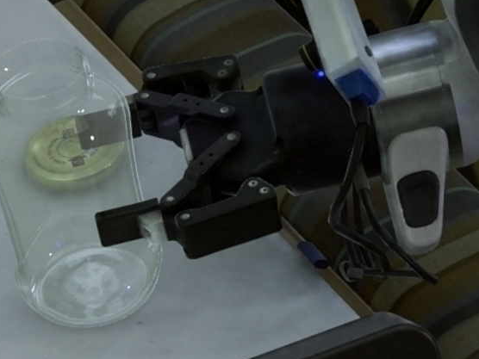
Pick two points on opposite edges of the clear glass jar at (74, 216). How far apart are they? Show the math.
True span ≈ 17.7 cm
Opposite edges: (33, 39), (100, 326)
Apparent span = √((100 − 33)² + (326 − 39)²) = 295 px
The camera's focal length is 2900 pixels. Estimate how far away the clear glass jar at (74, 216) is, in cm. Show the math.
Depth = focal length × true span ÷ apparent span = 2900 × 17.7 ÷ 295 = 174.0 cm
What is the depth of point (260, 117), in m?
1.70
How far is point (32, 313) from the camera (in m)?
1.75
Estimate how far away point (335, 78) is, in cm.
158.3
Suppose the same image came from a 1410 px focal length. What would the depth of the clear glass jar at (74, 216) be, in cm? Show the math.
Depth = focal length × true span ÷ apparent span = 1410 × 17.7 ÷ 295 = 84.6 cm
